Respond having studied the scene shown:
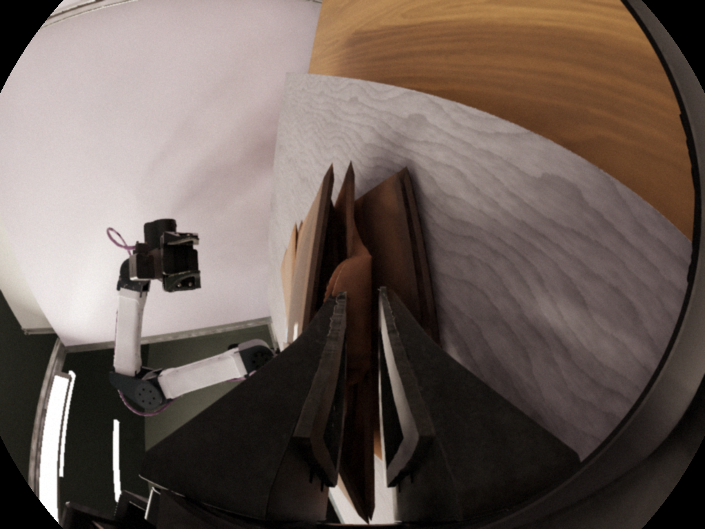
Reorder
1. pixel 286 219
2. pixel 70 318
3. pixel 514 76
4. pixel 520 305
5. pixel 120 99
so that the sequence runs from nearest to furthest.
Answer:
pixel 520 305 → pixel 514 76 → pixel 286 219 → pixel 120 99 → pixel 70 318

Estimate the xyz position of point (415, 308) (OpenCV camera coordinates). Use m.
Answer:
(0.023, 0.016, 0.096)

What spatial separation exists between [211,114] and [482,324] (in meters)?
0.649

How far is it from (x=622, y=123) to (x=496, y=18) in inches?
4.49

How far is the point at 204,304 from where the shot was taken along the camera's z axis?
2.523ft

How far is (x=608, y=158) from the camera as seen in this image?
0.081 meters

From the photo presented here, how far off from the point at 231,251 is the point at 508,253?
753mm

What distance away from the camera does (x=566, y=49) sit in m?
0.080

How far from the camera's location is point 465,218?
80 mm

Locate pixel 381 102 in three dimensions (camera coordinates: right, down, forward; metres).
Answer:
(0.014, -0.078, 0.113)

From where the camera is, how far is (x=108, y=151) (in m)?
0.404

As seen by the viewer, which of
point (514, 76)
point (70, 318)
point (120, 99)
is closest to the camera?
point (514, 76)

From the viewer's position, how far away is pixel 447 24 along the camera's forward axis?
0.489 feet

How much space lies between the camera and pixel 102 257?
526mm

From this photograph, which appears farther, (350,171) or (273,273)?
(273,273)

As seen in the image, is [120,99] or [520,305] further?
[120,99]

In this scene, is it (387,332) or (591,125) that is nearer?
(387,332)

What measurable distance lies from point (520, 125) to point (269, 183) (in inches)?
24.51

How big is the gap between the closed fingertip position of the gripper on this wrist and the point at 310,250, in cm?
2.8

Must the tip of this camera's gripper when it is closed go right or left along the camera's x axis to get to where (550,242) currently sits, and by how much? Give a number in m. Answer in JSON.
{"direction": "right", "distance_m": 0.045}

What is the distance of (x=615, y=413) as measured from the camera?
3.5 cm

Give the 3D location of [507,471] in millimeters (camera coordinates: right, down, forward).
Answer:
(20, 27, 24)

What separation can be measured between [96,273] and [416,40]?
35.91 inches

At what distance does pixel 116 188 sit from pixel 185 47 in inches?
14.38

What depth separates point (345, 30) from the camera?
300 mm

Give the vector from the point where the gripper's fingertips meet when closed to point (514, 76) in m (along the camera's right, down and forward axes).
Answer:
(0.096, -0.130, 0.018)

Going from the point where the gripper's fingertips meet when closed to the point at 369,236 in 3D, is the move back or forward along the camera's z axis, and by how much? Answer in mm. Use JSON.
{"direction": "forward", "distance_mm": 20}
